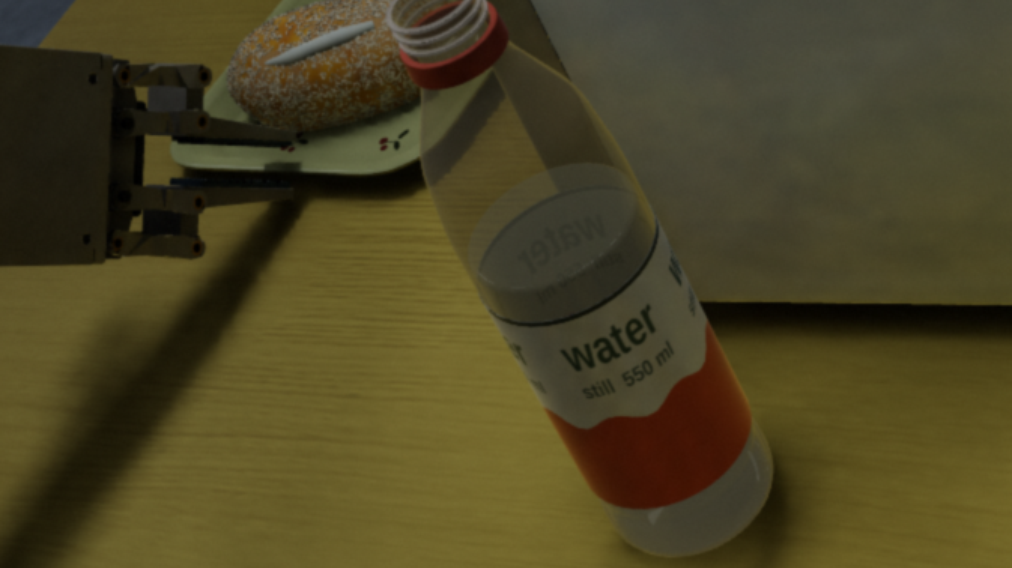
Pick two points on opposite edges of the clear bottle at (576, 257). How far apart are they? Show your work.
Real size ≈ 5.7 cm
Edges: (485, 306), (656, 216)
Size in the image = sqrt((656 - 485)^2 + (306 - 216)^2) = 193 px
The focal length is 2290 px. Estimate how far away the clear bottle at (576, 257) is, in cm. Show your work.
Depth = focal length * real size / size in the image = 2290 * 5.7 / 193 = 67.6 cm
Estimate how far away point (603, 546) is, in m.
0.761
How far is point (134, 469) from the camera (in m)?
0.894
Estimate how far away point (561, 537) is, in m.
0.772
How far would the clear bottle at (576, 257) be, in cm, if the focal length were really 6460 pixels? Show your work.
Depth = focal length * real size / size in the image = 6460 * 5.7 / 193 = 190.8 cm
